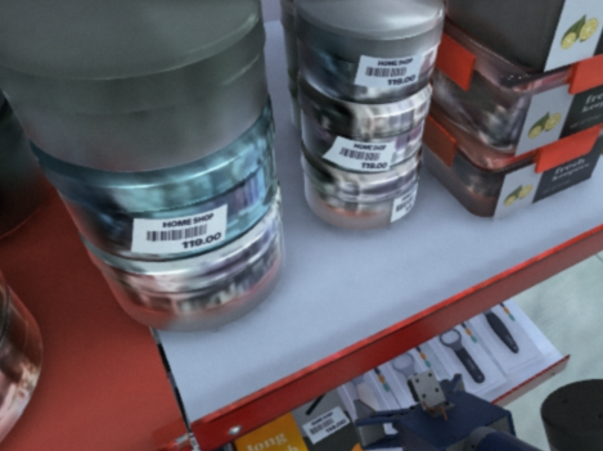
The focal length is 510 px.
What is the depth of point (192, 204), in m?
0.29
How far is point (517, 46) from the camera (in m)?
0.36
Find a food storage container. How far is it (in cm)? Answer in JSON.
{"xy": [496, 111], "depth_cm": 39.6}
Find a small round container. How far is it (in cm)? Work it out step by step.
Position in the image: (373, 64)
Edge pixels: (297, 37), (442, 37)
Size in the image = 442 - 297 = 145 px
Physical size ≈ 9.9 cm
Depth = focal length * physical size / size in the image = 510 * 9.9 / 145 = 34.8 cm
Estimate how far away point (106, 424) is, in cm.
33.5
